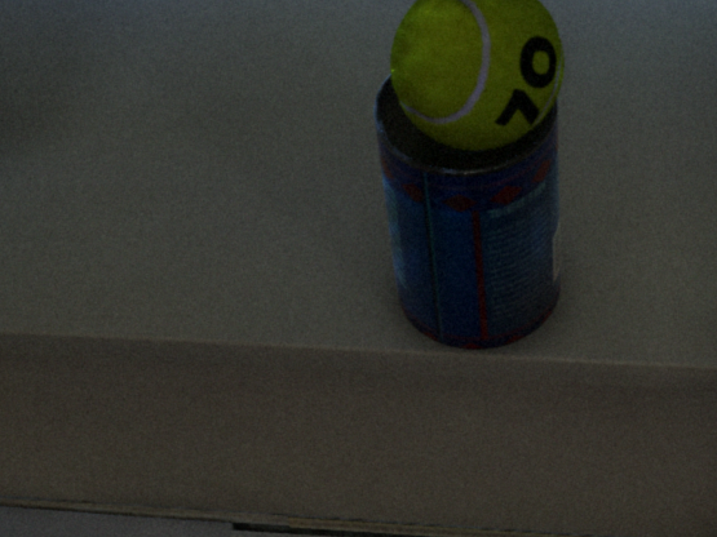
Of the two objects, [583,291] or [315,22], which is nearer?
[583,291]

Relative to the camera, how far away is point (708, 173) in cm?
86.1

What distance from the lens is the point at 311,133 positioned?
90.3cm

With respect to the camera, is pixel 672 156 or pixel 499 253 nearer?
pixel 499 253

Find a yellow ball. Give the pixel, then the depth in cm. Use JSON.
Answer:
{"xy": [454, 83], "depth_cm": 68.8}

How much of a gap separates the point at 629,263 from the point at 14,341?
0.920ft

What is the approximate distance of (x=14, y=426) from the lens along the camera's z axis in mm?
937

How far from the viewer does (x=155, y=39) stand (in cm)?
95.8

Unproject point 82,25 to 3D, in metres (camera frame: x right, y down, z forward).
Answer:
(-0.144, -0.127, 0.971)

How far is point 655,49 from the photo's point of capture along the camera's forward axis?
918 millimetres

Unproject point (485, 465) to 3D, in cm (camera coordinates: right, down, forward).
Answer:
(6.2, 9.6, 90.4)

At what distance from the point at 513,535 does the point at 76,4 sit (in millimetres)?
359

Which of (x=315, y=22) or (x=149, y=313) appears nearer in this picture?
(x=149, y=313)

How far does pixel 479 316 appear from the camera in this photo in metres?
0.789

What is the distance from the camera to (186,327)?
83.2cm

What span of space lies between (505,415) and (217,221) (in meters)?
0.163

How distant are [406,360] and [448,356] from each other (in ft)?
0.064

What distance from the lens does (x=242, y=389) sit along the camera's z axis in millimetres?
883
